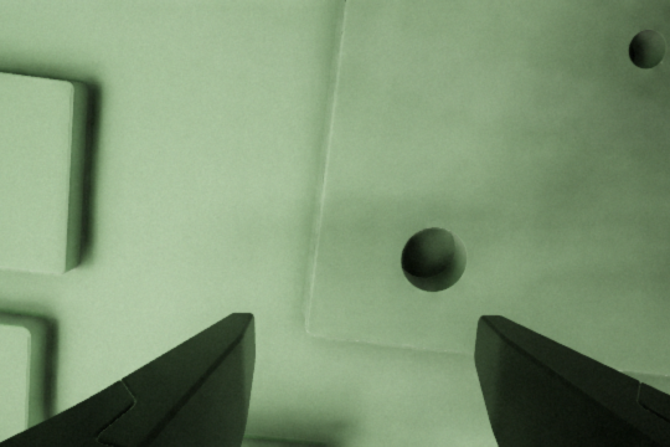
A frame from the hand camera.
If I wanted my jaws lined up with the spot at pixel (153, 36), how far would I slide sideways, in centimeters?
left: 5.2 centimeters
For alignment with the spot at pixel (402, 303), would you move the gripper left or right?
right
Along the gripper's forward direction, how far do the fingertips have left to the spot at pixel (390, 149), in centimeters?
~4.0 centimeters
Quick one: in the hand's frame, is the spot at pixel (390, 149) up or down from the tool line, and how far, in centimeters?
up: 3.1 centimeters
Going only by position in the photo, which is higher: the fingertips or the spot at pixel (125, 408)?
the fingertips
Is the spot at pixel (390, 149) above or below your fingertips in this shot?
above
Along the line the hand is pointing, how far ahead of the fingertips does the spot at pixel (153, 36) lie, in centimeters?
~5.7 centimeters
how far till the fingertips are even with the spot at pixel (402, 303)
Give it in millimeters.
~34 millimeters
